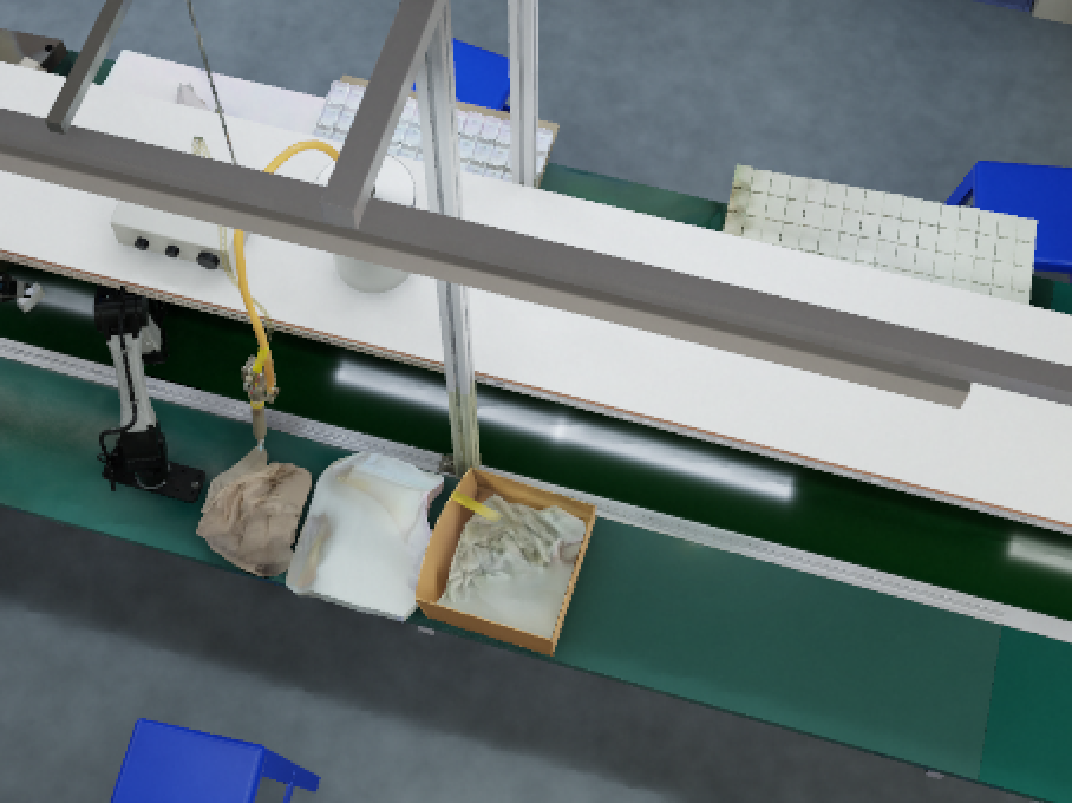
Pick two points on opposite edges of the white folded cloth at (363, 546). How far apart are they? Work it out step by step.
Real size ≈ 31.0 cm
Opposite edges: (347, 606), (389, 456)
Size in pixels = √((389 - 347)² + (606 - 456)²) = 156 px
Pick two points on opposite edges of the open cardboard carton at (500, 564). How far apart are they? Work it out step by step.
Real size ≈ 29.6 cm
Opposite edges: (479, 632), (526, 484)
Size in pixels = √((526 - 479)² + (632 - 484)²) = 155 px
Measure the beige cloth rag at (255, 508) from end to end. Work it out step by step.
Real size ≈ 21.7 cm
Opposite edges: (236, 566), (270, 463)
Size in pixels = √((270 - 236)² + (566 - 463)²) = 108 px
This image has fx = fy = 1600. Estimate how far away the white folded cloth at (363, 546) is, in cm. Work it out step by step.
Depth = focal length × real size / size in pixels = 1600 × 31.0 / 156 = 317.9 cm
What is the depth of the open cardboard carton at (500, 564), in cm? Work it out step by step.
Depth = focal length × real size / size in pixels = 1600 × 29.6 / 155 = 305.5 cm
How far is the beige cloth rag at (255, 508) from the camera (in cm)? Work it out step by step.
Depth = focal length × real size / size in pixels = 1600 × 21.7 / 108 = 321.5 cm
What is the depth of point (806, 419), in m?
2.776
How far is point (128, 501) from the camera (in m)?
3.177
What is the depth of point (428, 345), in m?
2.861
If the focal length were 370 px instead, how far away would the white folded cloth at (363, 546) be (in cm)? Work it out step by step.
Depth = focal length × real size / size in pixels = 370 × 31.0 / 156 = 73.5 cm
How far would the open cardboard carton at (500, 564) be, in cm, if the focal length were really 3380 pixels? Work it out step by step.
Depth = focal length × real size / size in pixels = 3380 × 29.6 / 155 = 645.5 cm
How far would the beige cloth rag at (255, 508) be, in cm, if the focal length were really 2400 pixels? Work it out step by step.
Depth = focal length × real size / size in pixels = 2400 × 21.7 / 108 = 482.2 cm
